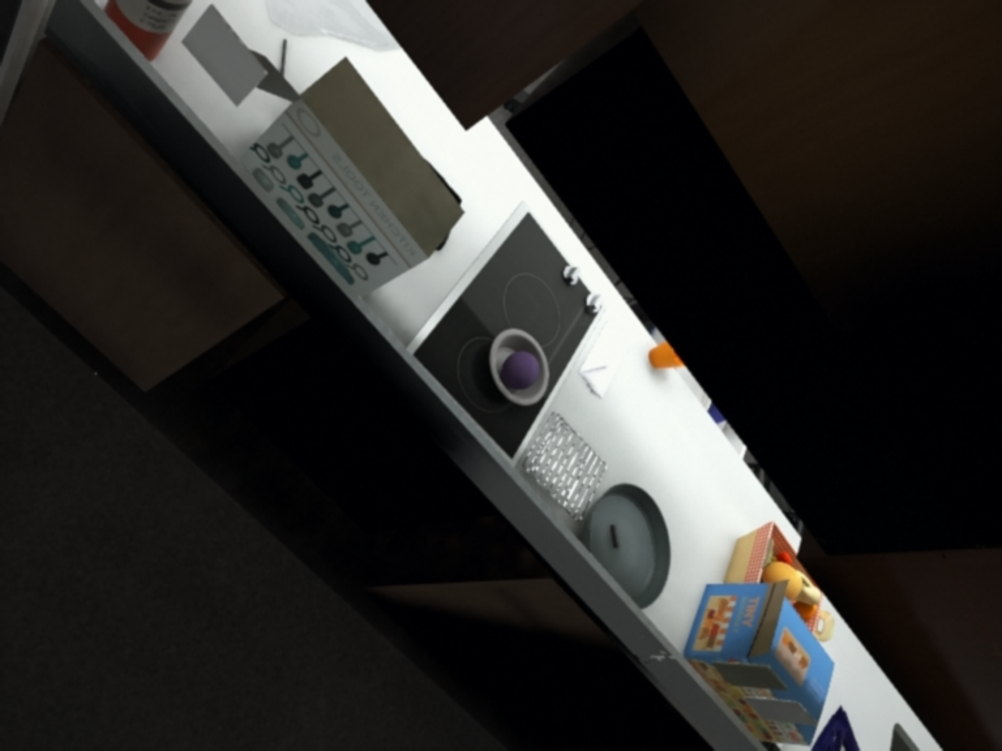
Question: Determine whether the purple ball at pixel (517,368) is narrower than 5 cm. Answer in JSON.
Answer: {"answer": false}

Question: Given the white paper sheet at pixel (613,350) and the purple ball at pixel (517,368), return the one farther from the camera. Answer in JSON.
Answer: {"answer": "white paper sheet"}

